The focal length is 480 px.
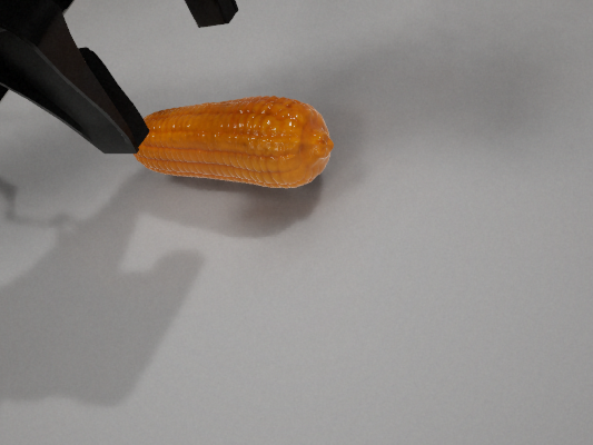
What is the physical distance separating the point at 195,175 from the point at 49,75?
10.2cm

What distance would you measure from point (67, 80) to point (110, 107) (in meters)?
0.021

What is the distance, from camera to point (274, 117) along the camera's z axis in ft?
0.724

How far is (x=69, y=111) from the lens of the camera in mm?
189

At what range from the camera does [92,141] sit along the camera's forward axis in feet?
0.658

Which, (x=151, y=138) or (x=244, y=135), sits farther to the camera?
(x=151, y=138)

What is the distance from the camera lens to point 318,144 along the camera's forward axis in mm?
221

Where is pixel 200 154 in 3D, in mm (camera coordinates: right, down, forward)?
(-49, -35, 242)

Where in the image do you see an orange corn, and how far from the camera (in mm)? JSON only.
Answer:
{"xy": [276, 157], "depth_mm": 220}

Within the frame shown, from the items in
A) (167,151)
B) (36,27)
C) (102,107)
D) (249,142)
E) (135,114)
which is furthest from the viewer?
(167,151)

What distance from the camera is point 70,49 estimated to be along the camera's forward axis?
0.154m

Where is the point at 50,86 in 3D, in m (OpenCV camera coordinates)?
(-0.092, -0.051, 0.176)

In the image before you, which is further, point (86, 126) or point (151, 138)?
point (151, 138)

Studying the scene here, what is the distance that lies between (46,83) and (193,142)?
0.077 m

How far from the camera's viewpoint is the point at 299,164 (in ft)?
0.728

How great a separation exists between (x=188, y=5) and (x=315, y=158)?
0.103 m

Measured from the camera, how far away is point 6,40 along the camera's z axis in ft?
0.517

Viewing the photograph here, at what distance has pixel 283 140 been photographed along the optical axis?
216 mm
